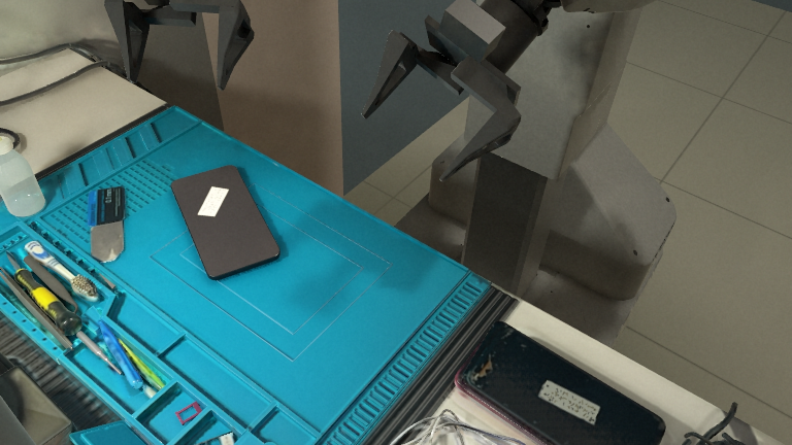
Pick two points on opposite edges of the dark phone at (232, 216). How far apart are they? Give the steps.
Actual size ≈ 7.6 cm
Edges: (190, 234), (257, 207)
Size in the image = √((257 - 190)² + (234 - 207)²) = 72 px
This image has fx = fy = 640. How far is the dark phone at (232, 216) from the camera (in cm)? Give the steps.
Depth = focal length × actual size / size in the image = 640 × 7.6 / 72 = 67.6 cm
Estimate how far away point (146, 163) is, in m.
0.750
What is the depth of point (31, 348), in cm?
57.2
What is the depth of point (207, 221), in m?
0.674
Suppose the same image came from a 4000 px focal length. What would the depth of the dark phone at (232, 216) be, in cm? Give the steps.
Depth = focal length × actual size / size in the image = 4000 × 7.6 / 72 = 422.2 cm
